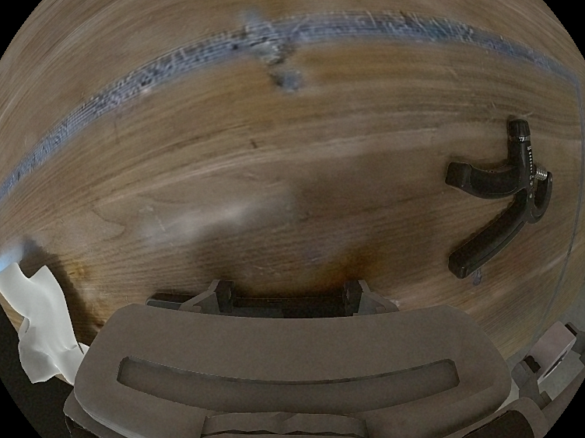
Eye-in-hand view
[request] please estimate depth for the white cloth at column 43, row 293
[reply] 5.7 inches
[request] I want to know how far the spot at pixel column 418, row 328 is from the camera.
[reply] 3.6 inches
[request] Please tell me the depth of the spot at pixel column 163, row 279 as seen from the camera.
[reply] 6.2 inches
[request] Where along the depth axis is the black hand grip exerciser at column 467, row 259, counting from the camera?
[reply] 5.3 inches
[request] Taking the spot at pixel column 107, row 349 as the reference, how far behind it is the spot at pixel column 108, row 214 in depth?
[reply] 2.8 inches
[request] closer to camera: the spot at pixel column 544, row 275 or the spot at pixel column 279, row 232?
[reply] the spot at pixel column 279, row 232
